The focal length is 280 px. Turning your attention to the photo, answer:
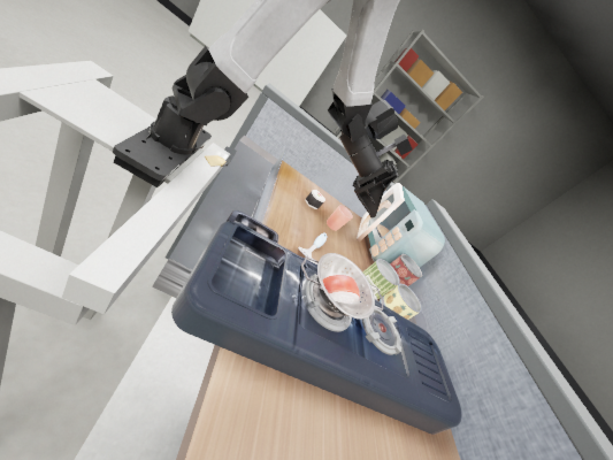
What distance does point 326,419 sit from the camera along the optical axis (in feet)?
1.031

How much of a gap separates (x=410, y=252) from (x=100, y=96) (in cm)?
64.6

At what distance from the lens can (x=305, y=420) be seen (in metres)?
0.299

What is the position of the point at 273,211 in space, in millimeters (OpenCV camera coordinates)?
(-64, -37, 546)

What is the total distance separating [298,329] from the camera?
1.045ft

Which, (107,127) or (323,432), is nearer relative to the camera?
(323,432)

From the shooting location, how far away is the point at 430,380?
41.5 cm

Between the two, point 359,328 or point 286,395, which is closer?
point 286,395

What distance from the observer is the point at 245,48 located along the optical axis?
1.222 feet

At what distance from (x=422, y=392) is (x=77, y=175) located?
773mm

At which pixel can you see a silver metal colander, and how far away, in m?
(361,280), 0.402 m

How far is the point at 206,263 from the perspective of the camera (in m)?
0.303

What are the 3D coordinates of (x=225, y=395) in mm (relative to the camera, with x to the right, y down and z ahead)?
(-77, 159, 269)

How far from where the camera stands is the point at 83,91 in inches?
17.25

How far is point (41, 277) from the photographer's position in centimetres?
27.8

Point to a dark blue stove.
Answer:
(271, 300)

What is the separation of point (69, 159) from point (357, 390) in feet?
2.234

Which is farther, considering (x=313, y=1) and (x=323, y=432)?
(x=313, y=1)

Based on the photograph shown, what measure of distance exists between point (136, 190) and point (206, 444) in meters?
0.537
